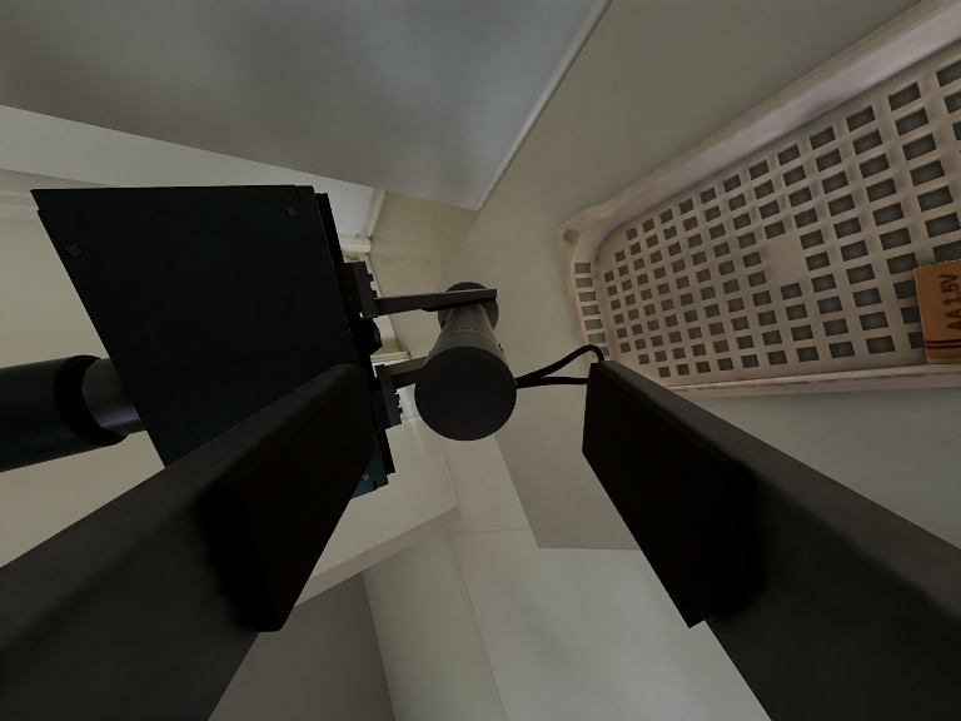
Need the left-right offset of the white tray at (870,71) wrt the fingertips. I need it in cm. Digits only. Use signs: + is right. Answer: +20
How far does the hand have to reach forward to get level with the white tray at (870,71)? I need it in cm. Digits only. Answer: 12
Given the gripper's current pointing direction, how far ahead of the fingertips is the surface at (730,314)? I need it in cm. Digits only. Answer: 15
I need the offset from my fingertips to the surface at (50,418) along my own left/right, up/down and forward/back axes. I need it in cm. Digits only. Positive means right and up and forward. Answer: [-16, -2, +4]
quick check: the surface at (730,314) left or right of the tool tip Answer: right
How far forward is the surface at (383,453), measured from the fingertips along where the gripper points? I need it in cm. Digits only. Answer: 8
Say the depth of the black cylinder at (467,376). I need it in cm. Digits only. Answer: 8
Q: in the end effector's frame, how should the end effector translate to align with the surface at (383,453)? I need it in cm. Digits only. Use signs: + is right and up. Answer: [-5, -7]
